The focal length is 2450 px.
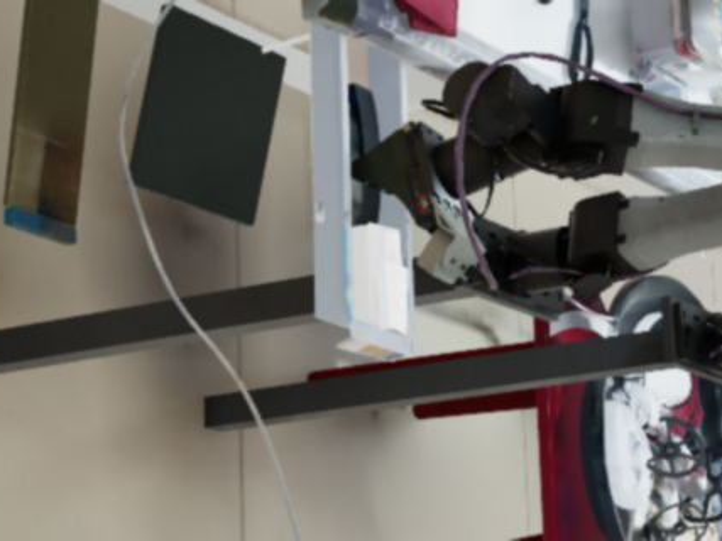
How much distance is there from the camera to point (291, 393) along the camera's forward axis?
10.570ft

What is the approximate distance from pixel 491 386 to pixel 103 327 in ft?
1.801

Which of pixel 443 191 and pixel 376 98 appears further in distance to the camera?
pixel 376 98

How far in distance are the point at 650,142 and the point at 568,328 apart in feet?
3.601

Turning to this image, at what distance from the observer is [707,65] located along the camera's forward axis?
2.834m

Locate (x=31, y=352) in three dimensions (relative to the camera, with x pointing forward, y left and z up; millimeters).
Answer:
(2816, 379, -94)

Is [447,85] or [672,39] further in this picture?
[672,39]

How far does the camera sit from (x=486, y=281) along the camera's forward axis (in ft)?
7.524

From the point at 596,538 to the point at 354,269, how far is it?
3.372 ft

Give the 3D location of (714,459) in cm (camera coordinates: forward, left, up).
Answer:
(353.7, -51.0, -27.2)

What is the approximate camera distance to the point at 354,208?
2410 millimetres

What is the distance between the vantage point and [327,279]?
2.347m

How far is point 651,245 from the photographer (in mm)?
2394

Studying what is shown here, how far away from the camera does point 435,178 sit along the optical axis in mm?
2304

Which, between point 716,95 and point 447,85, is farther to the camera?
point 716,95

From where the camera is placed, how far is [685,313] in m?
2.871

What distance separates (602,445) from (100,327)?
0.745 m
